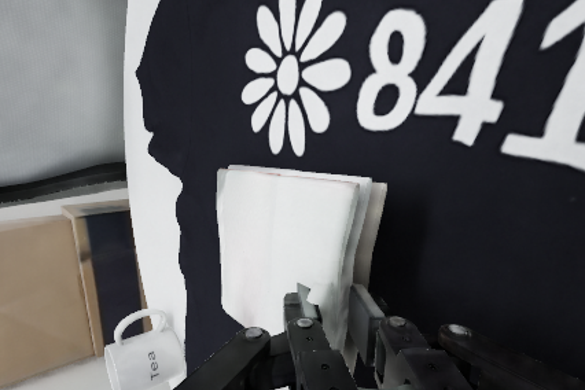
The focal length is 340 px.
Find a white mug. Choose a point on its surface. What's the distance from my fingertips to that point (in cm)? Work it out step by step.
Where the fingertips would meet: at (328, 301), depth ≈ 16.7 cm
White mug: at (129, 356), depth ≈ 48.2 cm
Forward = object depth - fingertip depth = 48.2 - 16.7 = 31.5 cm
Right of the fingertips ≈ -22.2 cm
Down from the fingertips ≈ 13.7 cm
Straight-line distance = √(forward² + right² + down²) = √(31.5² + (-22.2)² + 13.7²) = 40.9 cm
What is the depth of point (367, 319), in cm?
13.0
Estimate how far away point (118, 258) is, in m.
1.26
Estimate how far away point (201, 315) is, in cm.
42.0
